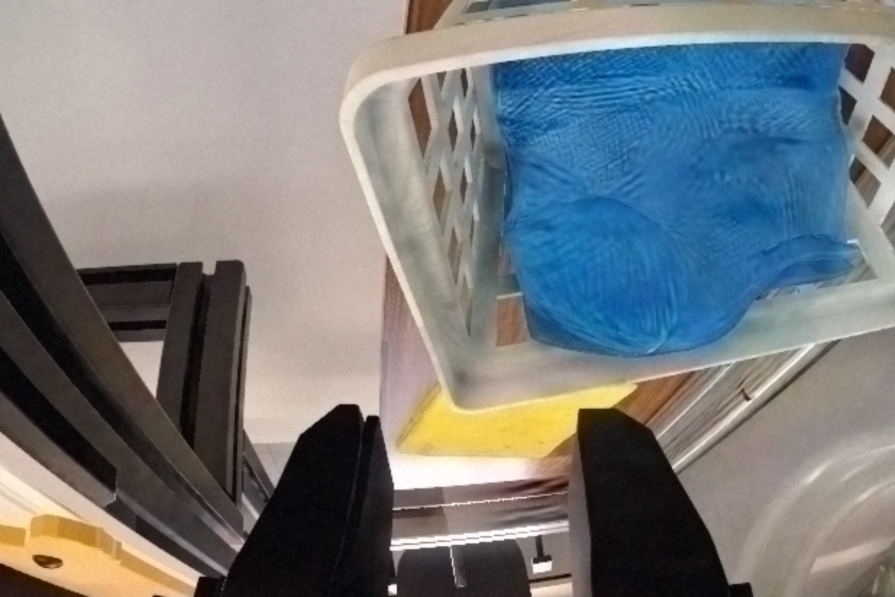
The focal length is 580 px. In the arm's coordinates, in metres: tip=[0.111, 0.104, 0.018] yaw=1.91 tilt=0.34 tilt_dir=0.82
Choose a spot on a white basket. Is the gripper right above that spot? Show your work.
White basket: at (455, 48)
Where the gripper would land: (435, 122)
Gap right in the picture ≈ 0.003 m
Gap up in the picture ≈ 0.059 m
Picture right, in the arm's axes = (cos(yaw), sin(yaw)) = (cos(1.91), sin(1.91)) = (-0.333, 0.943)
Picture up, in the arm's axes = (-sin(yaw), cos(yaw)) = (-0.943, -0.333)
Move = gap right × picture right + gap up × picture up = 0.003 × (-0.333, 0.943) + 0.059 × (-0.943, -0.333) = (-0.057, -0.017) m
Goal = tip + move = (0.111, 0.104) + (-0.057, -0.017) = (0.054, 0.087) m
Length of the move = √((-0.057)² + (-0.017)²) = 0.059 m
Lined up (within 0.02 m)? 0.059 ≥ 0.02, so no
